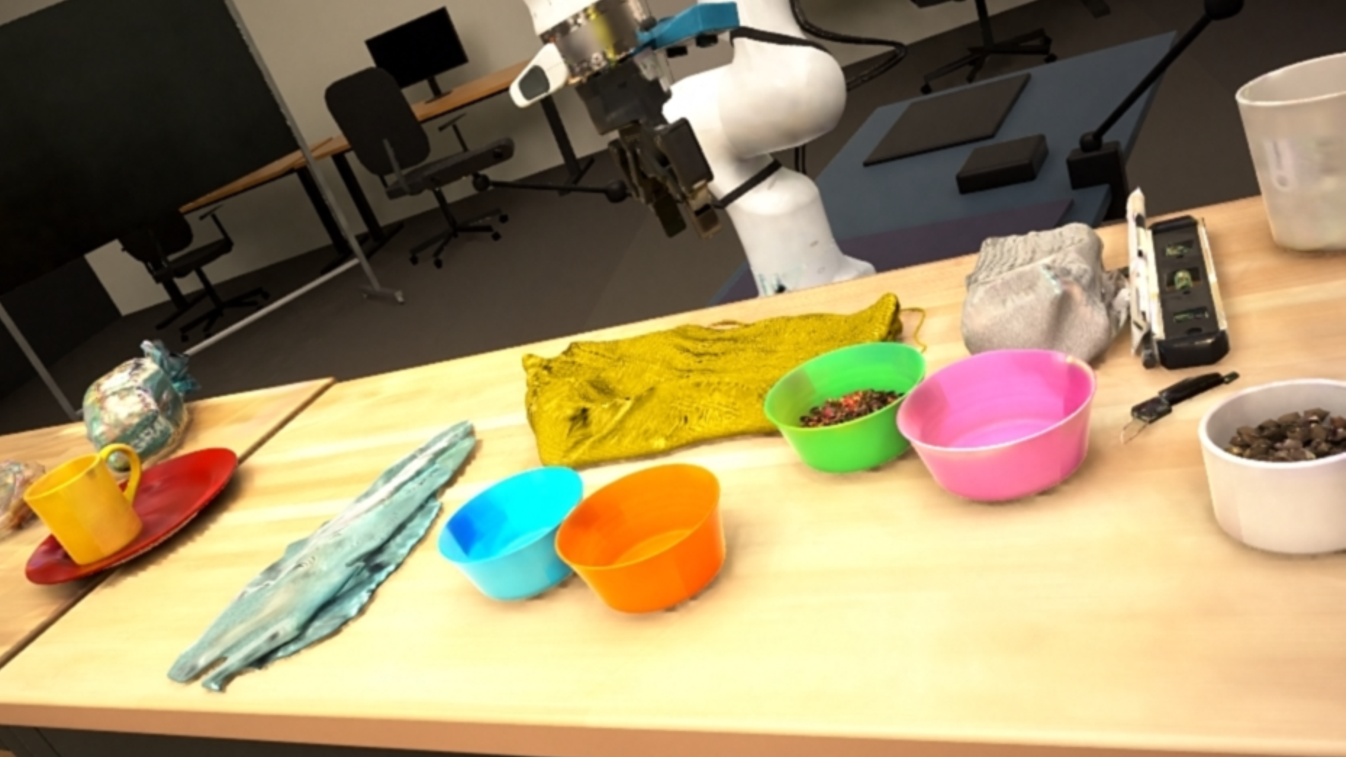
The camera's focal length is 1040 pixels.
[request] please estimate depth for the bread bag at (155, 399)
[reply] Somewhere near 146.5 centimetres.
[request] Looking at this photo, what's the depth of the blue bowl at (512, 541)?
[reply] Estimated at 83.5 centimetres.
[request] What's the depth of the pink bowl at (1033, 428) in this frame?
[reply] I'd estimate 69.3 centimetres.
